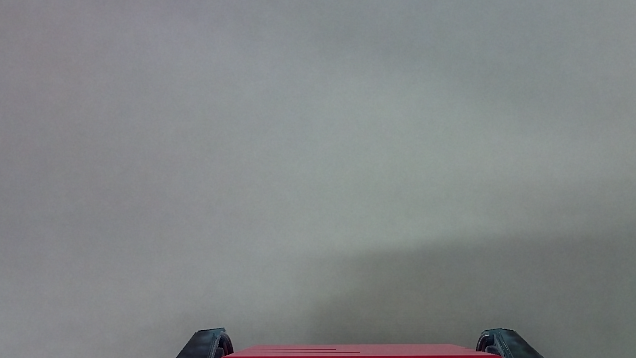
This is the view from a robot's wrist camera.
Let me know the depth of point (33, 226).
0.150 meters.

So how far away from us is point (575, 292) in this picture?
0.145 meters.

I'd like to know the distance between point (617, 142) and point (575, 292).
0.029 meters.

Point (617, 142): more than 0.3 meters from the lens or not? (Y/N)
N.

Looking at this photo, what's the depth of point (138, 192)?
0.151 meters.

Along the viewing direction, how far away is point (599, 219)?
0.147 meters.

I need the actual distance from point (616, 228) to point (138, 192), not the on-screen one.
0.087 meters.

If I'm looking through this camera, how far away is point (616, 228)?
0.147 meters.

